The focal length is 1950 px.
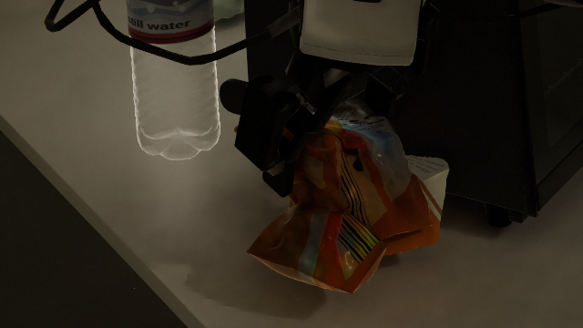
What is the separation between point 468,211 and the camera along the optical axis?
1363 mm

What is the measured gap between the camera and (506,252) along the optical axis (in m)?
1.314

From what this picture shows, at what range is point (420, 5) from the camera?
1.083 metres

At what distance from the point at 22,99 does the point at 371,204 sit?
1.314ft

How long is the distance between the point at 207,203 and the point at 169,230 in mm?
44

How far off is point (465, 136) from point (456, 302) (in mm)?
118

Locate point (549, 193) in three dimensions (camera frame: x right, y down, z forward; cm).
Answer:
(17.5, 2.0, 132.4)

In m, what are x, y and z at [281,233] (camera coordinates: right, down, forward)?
(-0.006, 0.045, 1.252)

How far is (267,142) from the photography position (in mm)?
1171

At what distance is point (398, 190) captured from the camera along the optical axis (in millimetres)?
1245

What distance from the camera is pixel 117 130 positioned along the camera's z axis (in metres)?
1.486

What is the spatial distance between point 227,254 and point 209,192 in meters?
0.087

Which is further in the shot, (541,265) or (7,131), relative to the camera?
(7,131)

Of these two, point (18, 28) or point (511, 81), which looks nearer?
point (511, 81)

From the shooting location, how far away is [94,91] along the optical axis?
154.5 centimetres

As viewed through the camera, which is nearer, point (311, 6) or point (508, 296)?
point (311, 6)

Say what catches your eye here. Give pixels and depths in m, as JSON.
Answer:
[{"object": "orange snack bag", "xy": [391, 207], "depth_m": 1.251}]

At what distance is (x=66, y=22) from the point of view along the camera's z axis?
1127 mm
